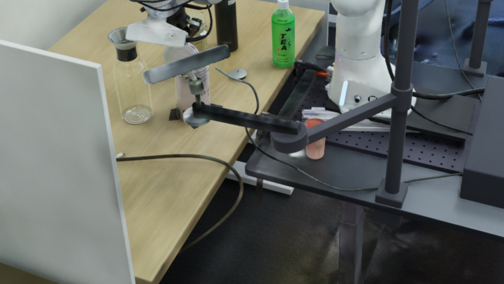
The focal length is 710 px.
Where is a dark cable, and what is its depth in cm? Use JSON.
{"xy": [120, 159], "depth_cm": 171.8}
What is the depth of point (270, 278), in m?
2.346
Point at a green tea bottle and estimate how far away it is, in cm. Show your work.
Position in the image: (282, 48)
Endpoints: (272, 38), (294, 38)
Size in the image = 294 - 272 = 22 px
Physical size ≈ 6.4 cm
Depth = focal length * physical size / size in the image = 710 * 6.4 / 22 = 206.5 cm
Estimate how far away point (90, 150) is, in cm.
120.0
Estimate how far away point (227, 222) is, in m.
2.566
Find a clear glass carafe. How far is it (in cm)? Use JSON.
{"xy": [138, 95], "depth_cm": 179.9}
